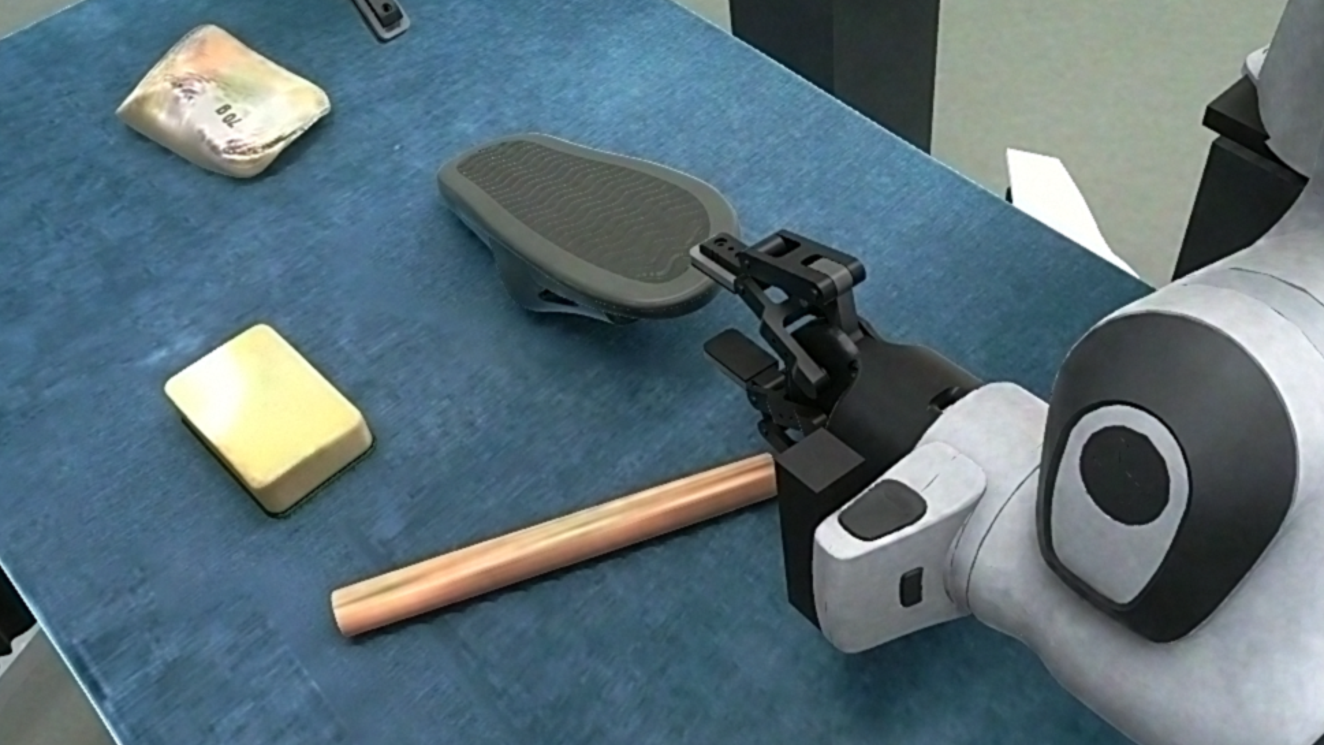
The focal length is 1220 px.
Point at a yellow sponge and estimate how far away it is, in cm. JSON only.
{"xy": [288, 444], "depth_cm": 67.2}
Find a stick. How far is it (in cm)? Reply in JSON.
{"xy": [495, 554], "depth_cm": 62.7}
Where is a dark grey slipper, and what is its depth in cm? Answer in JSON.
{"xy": [645, 237], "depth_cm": 66.4}
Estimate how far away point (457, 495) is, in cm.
68.1
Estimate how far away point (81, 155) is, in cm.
89.0
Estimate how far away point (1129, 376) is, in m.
0.38
